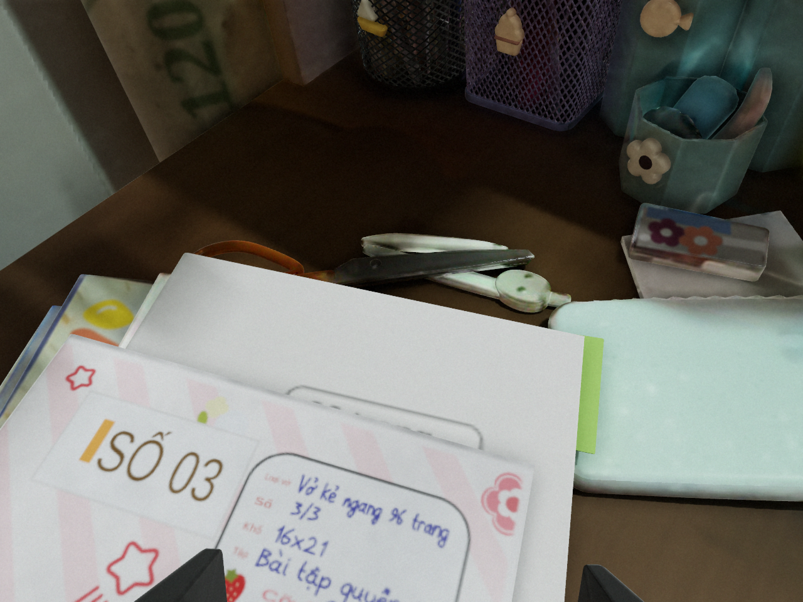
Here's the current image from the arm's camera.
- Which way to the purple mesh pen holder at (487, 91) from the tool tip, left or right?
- right
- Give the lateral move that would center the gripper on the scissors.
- 0.002m right
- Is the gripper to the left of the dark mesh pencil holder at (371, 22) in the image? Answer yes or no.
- no
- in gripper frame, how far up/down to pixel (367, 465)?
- 0.027m down
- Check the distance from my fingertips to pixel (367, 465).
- 0.078m
